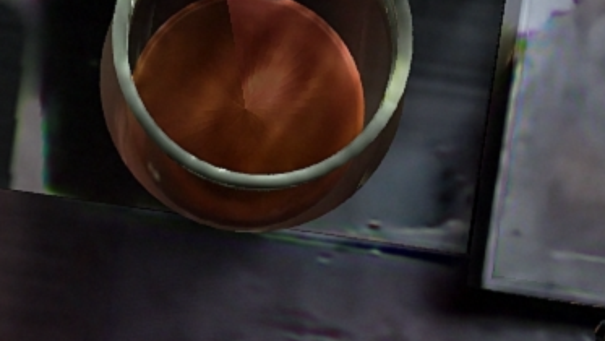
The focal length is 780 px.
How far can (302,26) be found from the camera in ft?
0.803

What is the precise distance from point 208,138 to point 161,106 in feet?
0.058

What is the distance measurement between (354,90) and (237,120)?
37 mm

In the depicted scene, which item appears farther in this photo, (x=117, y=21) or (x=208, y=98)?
(x=208, y=98)

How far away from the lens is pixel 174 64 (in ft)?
0.787

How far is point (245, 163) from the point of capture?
241mm

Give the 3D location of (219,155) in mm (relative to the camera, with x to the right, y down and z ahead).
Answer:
(-26, -5, 240)

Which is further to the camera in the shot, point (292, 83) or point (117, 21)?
point (292, 83)

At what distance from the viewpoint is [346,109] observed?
245mm

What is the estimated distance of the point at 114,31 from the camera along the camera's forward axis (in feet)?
0.460

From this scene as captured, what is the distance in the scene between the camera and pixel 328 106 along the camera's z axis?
244 mm

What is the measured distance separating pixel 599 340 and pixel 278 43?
0.511ft

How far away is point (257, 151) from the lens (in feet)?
0.791

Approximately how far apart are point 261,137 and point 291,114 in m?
0.011

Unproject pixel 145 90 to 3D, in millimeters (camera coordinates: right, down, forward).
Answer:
(-49, -25, 239)

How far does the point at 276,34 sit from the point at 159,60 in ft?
0.121

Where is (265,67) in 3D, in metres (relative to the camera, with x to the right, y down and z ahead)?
(-0.012, -0.032, 0.243)

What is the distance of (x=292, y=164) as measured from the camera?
242 millimetres

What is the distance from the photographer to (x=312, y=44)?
245 millimetres

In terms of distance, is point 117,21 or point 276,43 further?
point 276,43

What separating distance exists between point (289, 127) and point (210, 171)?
0.104m
